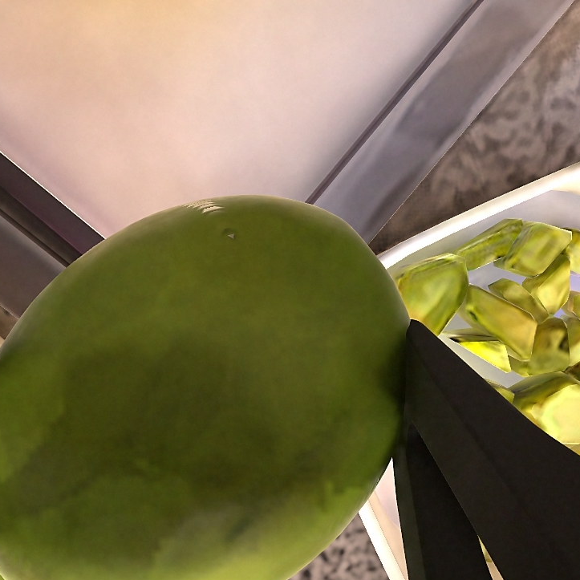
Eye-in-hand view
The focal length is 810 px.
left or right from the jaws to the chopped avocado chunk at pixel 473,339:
right
